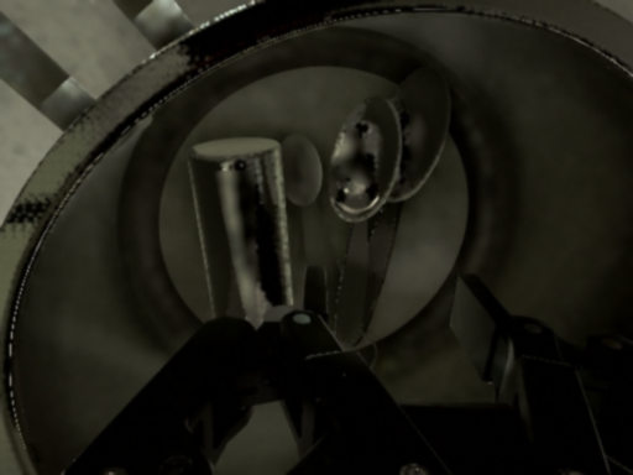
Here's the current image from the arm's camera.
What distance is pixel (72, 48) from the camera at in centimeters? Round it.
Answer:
Depth: 15cm.
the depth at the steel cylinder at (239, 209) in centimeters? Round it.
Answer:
It's about 14cm away.
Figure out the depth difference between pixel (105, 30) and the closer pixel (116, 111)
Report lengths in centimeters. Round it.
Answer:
My estimate is 8cm.
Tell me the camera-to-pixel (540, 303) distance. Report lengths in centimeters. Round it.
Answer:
Looks like 17cm.
